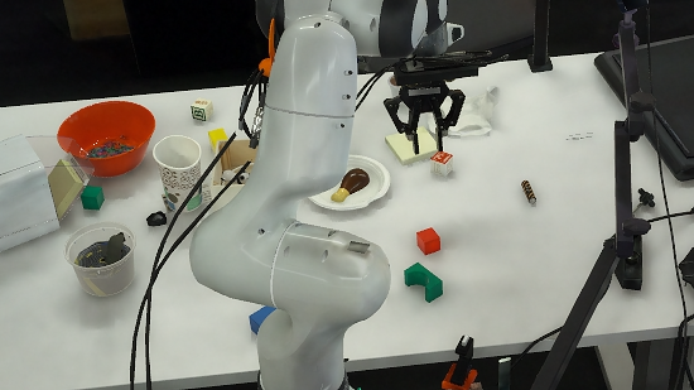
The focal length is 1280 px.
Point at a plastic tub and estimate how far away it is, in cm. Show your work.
Position in the image: (119, 271)
Edges: (89, 224), (121, 290)
Size in the image = √((121 - 89)² + (290 - 224)²) = 73 px
Actual size ≈ 12.3 cm
Depth = focal length × actual size / size in the image = 1280 × 12.3 / 73 = 215.7 cm
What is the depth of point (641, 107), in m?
1.716
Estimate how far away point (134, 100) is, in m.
2.504
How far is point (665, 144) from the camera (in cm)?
229.5
